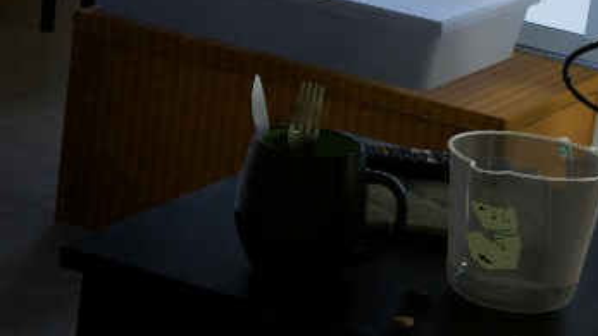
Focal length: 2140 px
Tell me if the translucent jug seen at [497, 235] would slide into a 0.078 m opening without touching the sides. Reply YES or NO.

NO

